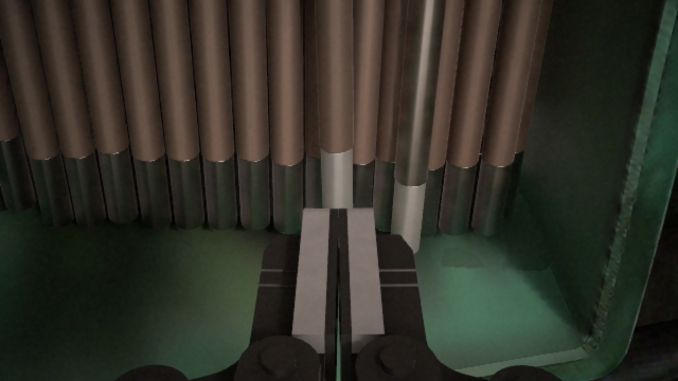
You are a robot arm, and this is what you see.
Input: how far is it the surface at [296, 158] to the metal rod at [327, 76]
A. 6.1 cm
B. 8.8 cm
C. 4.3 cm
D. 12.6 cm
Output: C
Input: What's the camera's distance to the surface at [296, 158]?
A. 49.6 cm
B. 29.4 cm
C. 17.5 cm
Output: B
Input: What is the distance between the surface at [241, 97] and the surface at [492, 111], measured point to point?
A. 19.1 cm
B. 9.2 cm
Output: B
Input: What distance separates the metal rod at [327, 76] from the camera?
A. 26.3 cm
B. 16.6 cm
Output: A
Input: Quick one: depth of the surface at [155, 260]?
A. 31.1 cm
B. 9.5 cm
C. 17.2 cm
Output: A
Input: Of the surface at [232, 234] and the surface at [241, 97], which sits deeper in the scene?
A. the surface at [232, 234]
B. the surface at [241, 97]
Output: A
